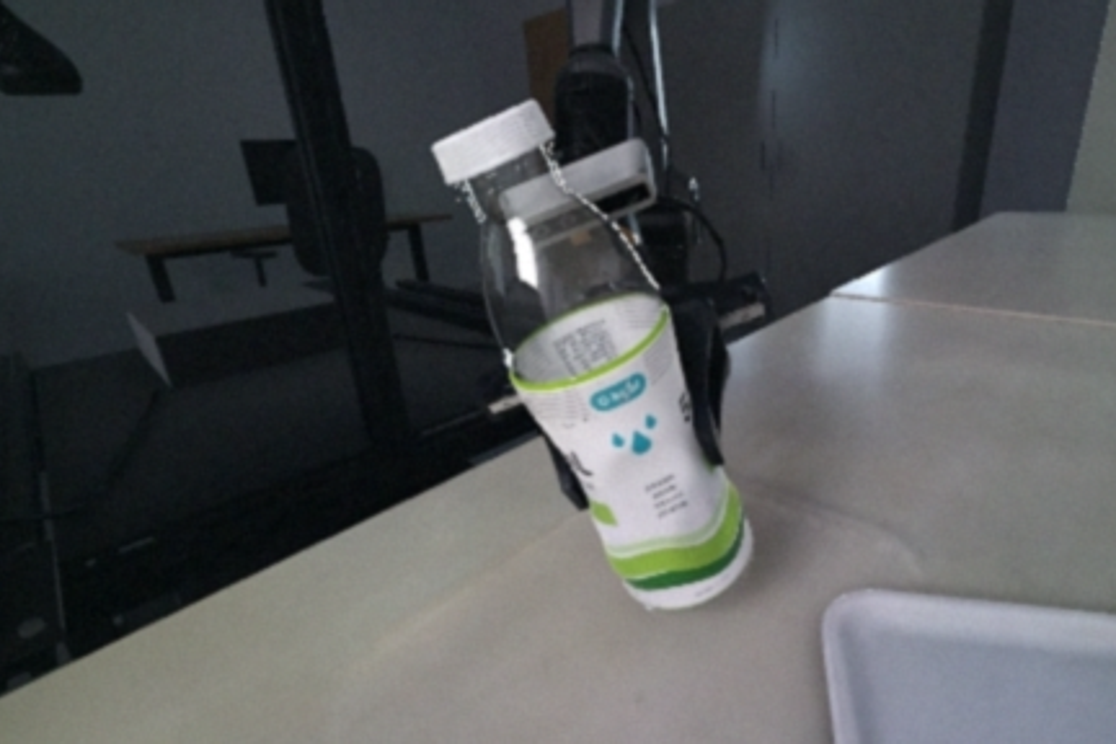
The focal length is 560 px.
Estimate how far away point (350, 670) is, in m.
0.271
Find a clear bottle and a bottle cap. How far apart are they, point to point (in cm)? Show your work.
Clear bottle: at (603, 344), depth ≈ 19.4 cm
Bottle cap: at (458, 148), depth ≈ 17.6 cm
Offset across the image ≈ 7.6 cm
Depth offset = 19.4 - 17.6 = 1.8 cm
Distance = sqrt(offset across the image^2 + depth offset^2) = sqrt(7.6^2 + 1.8^2) = 7.8 cm
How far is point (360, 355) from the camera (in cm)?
47.3
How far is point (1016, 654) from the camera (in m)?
0.255
